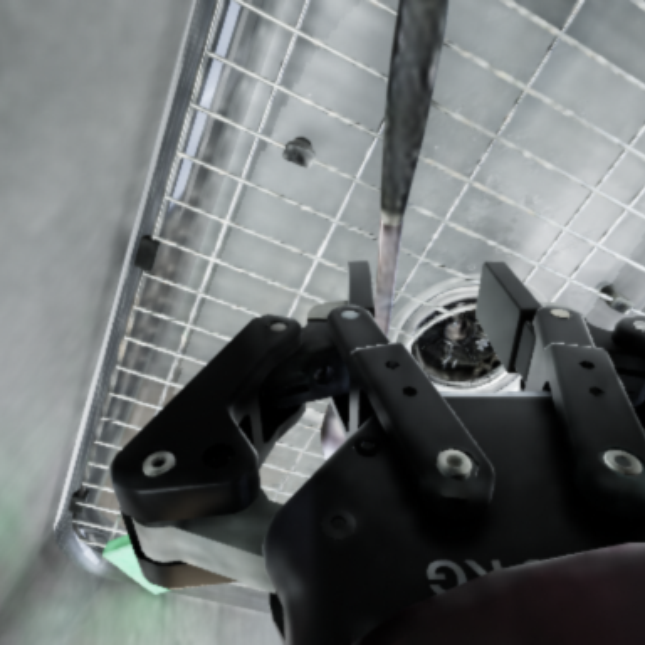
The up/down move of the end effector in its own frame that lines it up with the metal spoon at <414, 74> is 6 centimeters up.
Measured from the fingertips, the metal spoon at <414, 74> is 12 centimeters away.
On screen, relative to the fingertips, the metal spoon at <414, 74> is higher.
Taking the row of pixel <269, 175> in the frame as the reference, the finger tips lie below it.
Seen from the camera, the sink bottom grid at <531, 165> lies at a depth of 29 centimeters.
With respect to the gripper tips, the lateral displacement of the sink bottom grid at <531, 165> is 9 centimeters to the right.
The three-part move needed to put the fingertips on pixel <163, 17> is 10 centimeters to the left, 8 centimeters up and 8 centimeters forward.
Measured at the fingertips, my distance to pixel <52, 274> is 15 centimeters.
